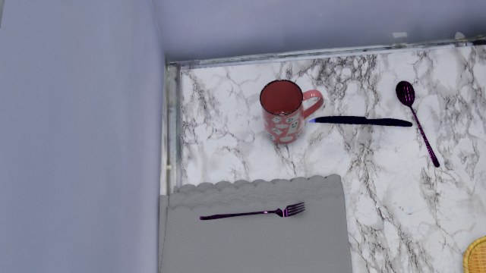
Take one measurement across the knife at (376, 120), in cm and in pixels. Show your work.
Actual span: about 20.4 cm
Opposite edges: (314, 118), (411, 122)
Span in the image = sqrt((411 - 314)^2 + (122 - 118)^2) = 97 px
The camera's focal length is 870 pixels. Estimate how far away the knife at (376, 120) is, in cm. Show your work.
Depth = focal length * actual span / span in the image = 870 * 20.4 / 97 = 183.0 cm
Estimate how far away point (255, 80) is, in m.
1.928
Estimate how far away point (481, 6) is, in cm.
190.3
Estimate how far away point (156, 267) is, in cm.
169.4
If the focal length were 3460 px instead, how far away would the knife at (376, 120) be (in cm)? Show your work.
Depth = focal length * actual span / span in the image = 3460 * 20.4 / 97 = 727.7 cm
